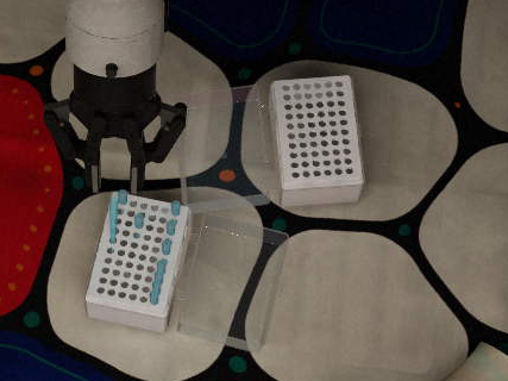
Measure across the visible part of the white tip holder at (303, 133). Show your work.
Real size ~ 18.6 cm
Edge pixels: (173, 152), (360, 138)
Size in pixels = sqrt((360 - 173)**2 + (152 - 138)**2) = 188 px
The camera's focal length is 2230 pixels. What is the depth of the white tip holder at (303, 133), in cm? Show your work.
Distance = focal length * real size / size in pixels = 2230 * 18.6 / 188 = 220.6 cm
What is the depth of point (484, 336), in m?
2.184
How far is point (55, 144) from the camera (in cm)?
226.8
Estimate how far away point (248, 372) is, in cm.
217.5
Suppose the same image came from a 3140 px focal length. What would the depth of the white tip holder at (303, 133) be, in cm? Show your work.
Distance = focal length * real size / size in pixels = 3140 * 18.6 / 188 = 310.7 cm
